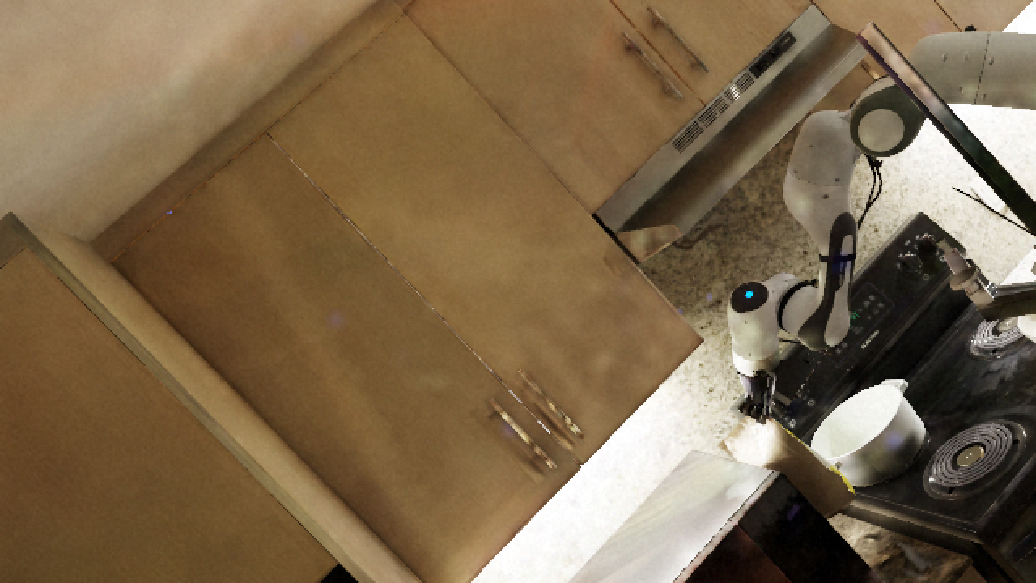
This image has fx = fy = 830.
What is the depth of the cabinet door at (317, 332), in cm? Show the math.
Physical size ≈ 97.8 cm
Opposite edges: (187, 198), (514, 536)
Size in the image = √((514 - 187)² + (536 - 198)²) = 470 px
Depth = focal length · physical size / size in the image = 830 · 97.8 / 470 = 172.7 cm
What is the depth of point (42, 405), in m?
1.281
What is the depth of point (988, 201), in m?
2.369
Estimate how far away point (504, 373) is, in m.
1.786
